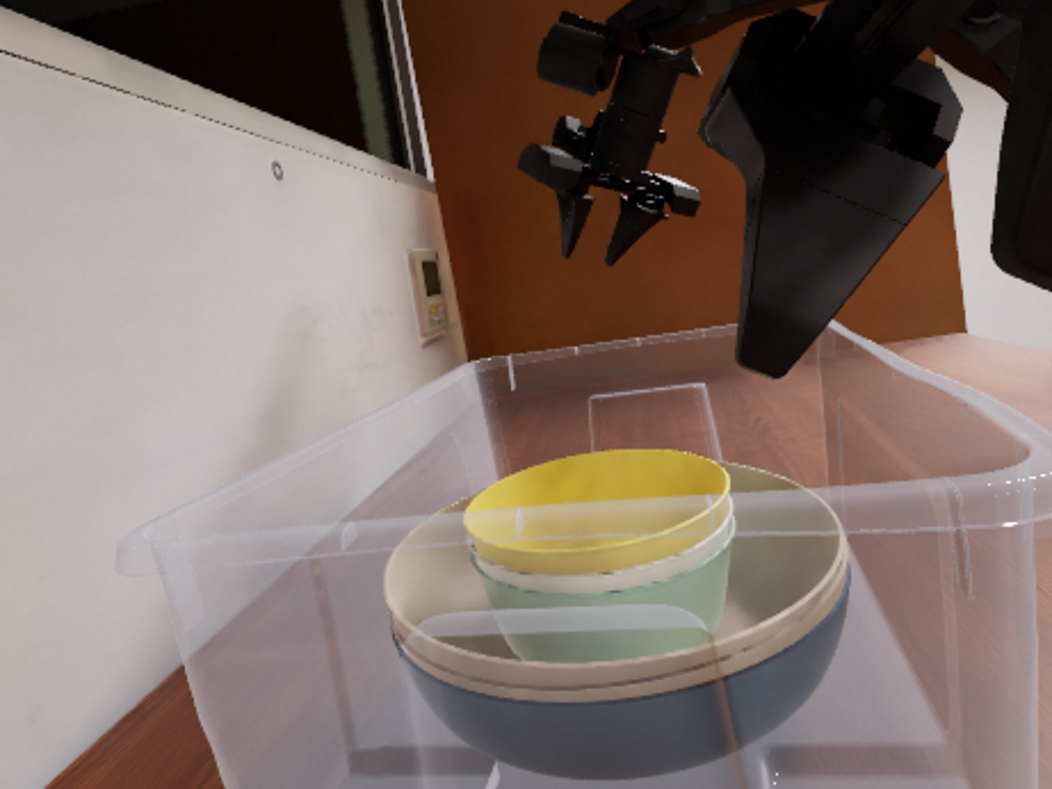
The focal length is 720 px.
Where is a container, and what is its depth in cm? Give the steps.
Position in the image: (612, 737)
Edge pixels: (167, 603), (1037, 654)
Apparent size = √((1037 − 167)² + (654 − 603)²) = 871 px
Real size ≈ 23.6 cm
Depth = focal length × real size ÷ apparent size = 720 × 23.6 ÷ 871 = 19.5 cm
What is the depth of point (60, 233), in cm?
39.1
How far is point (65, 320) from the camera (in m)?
0.39
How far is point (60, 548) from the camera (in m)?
0.36
